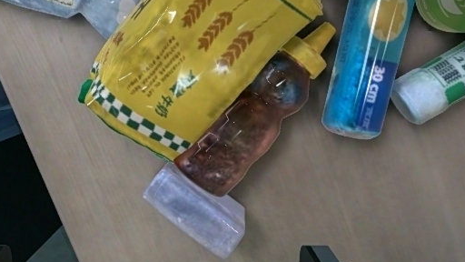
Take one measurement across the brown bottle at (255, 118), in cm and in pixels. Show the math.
Real size ≈ 12.1 cm
Edges: (194, 183), (305, 67)
Size in the image = √((305 − 194)² + (183 − 67)²) = 161 px
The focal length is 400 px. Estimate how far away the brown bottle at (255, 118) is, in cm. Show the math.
Depth = focal length × real size ÷ size in the image = 400 × 12.1 ÷ 161 = 30.1 cm
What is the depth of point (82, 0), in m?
0.315
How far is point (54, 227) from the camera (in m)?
0.545
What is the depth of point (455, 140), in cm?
33.5
